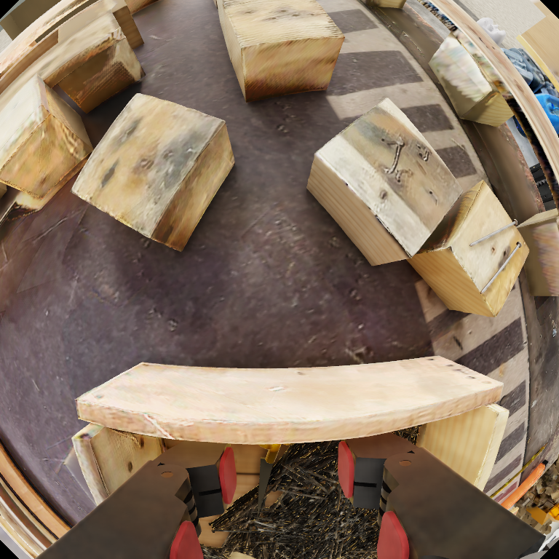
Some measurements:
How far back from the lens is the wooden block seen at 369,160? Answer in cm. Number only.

15.4

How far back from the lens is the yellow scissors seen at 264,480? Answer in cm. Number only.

17.9

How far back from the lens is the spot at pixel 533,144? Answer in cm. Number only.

16.0

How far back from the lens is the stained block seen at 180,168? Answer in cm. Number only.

15.3

